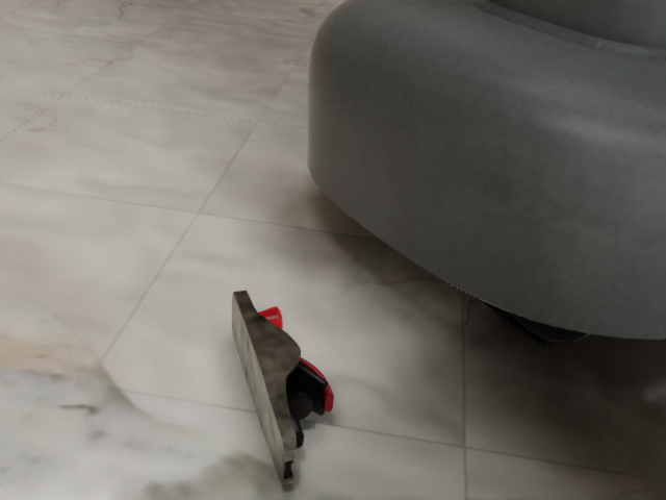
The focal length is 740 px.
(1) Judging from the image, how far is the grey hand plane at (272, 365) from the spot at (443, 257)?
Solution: 7.6 inches
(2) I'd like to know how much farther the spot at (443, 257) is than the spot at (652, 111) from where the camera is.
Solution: 4.2 inches
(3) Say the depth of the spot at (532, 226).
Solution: 23.9 inches
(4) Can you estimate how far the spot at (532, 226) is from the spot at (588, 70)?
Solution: 5.6 inches
